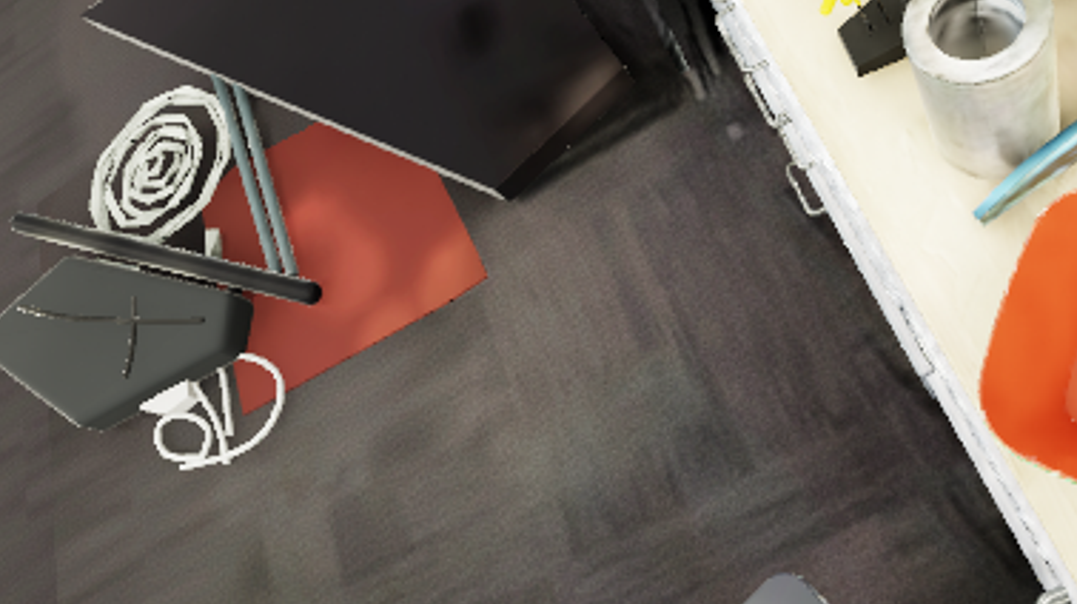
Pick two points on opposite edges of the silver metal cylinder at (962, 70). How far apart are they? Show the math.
Physical span ≈ 9.6 cm
Edges: (911, 73), (1056, 65)
Span in the image = √((1056 − 911)² + (73 − 65)²) = 145 px
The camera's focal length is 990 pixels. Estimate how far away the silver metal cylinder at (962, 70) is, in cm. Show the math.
Distance from the camera = focal length × physical span / span in the image = 990 × 9.6 / 145 = 65.5 cm
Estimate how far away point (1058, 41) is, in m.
0.796
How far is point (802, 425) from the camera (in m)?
1.660
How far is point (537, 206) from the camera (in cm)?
204.5
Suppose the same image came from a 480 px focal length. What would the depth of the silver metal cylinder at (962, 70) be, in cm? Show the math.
Distance from the camera = focal length × physical span / span in the image = 480 × 9.6 / 145 = 31.8 cm
